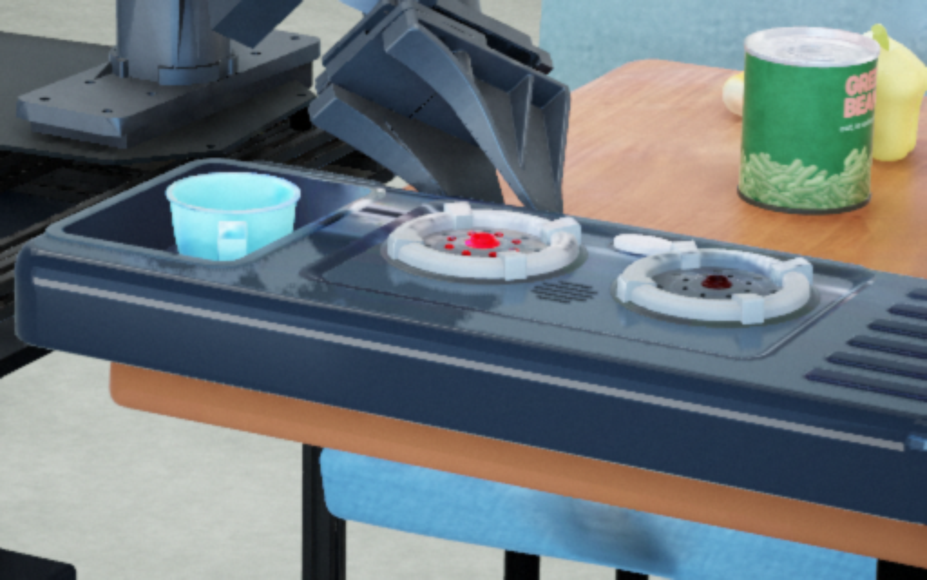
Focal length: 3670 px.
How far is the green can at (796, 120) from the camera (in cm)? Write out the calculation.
Actual span ≈ 6.6 cm
Endpoints: (742, 118), (874, 124)
Span in the image = sqrt((874 - 742)^2 + (124 - 118)^2) = 132 px
Depth = focal length * actual span / span in the image = 3670 * 6.6 / 132 = 183.5 cm
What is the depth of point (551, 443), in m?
1.52
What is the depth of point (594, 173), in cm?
190.0
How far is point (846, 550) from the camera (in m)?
1.48
